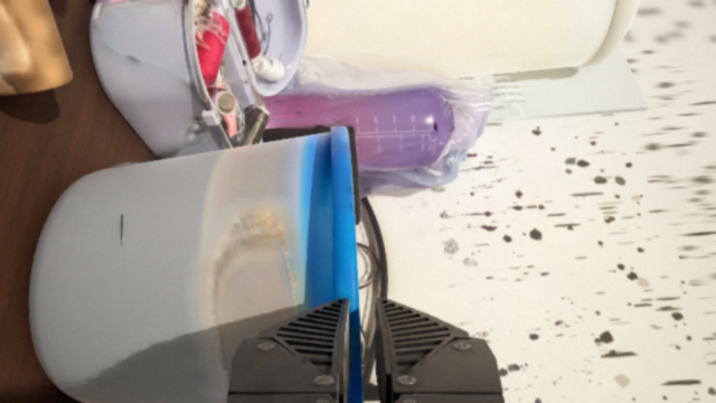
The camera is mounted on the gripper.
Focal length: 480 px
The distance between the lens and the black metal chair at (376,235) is 24.5in.
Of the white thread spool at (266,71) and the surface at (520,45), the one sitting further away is the surface at (520,45).
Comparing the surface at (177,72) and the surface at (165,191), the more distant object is the surface at (177,72).
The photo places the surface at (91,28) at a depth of 11.4in.
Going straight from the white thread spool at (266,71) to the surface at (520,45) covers 14.6in.
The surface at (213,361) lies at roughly 8.2in from the camera.
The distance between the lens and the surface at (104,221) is 8.9in.
